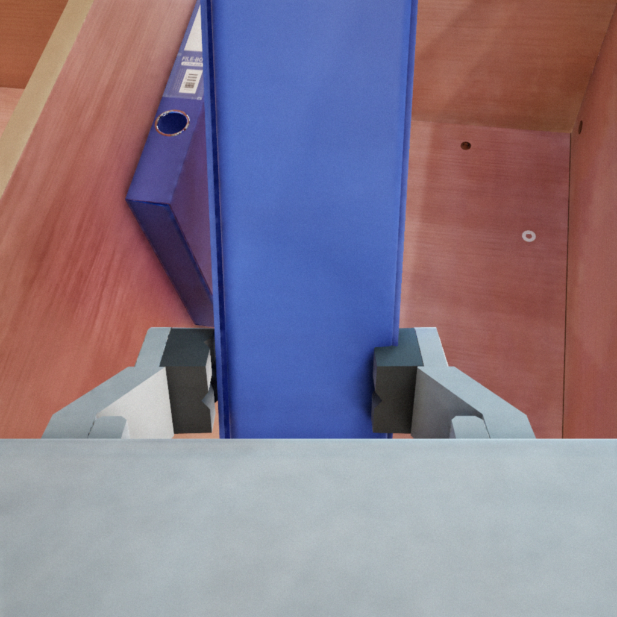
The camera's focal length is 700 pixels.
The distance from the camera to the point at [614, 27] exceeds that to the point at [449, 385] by 544 millimeters.
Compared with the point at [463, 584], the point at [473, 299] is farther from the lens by 667 millimeters.
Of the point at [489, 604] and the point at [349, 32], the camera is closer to the point at [489, 604].
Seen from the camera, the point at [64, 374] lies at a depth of 500 millimeters.
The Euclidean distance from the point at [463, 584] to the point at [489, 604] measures 4 millimeters.
